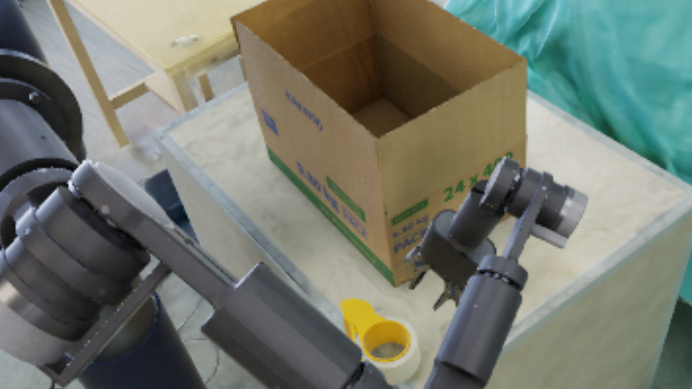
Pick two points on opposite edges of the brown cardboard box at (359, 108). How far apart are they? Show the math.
Actual size ~ 43.0 cm
Edges: (289, 177), (456, 15)
Size in pixels = sqrt((456 - 289)**2 + (177 - 15)**2) = 233 px
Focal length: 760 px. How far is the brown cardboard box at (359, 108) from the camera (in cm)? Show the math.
Depth = focal length * actual size / size in pixels = 760 * 43.0 / 233 = 140.3 cm
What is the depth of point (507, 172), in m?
0.811
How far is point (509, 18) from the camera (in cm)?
161.4
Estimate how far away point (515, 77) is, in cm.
114.3
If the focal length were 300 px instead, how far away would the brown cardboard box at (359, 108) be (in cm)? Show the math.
Depth = focal length * actual size / size in pixels = 300 * 43.0 / 233 = 55.4 cm
